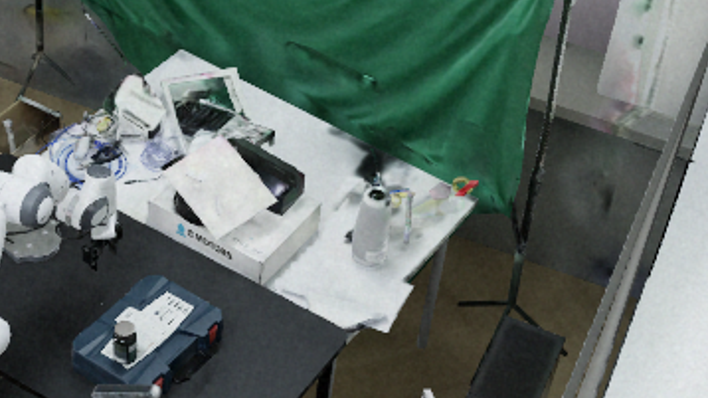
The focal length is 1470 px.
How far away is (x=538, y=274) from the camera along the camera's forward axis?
550.2 cm

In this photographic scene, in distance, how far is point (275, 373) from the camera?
406.5 centimetres

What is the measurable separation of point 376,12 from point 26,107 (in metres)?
1.373

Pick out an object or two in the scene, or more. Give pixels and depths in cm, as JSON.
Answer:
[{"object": "blue case", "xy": [188, 323], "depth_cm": 404.9}]

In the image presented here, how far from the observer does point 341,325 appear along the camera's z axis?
4.221 m

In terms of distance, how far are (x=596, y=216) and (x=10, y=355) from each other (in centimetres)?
224.6

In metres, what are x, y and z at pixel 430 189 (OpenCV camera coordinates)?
(0.244, -0.032, 4.725)

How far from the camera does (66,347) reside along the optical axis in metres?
4.055

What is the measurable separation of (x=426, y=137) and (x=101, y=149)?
1047 mm

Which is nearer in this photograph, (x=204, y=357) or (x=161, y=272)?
(x=204, y=357)

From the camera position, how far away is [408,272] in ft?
14.573

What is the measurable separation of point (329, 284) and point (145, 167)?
29.55 inches

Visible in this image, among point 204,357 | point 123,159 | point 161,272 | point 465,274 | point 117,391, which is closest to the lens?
point 117,391

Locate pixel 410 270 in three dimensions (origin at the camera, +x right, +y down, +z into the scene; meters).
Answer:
(0.170, 0.215, 4.449)

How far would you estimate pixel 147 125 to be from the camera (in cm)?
473.1

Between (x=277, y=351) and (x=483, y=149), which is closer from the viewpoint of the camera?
(x=277, y=351)

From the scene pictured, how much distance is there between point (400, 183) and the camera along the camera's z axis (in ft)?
15.525

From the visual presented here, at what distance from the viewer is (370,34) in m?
4.695
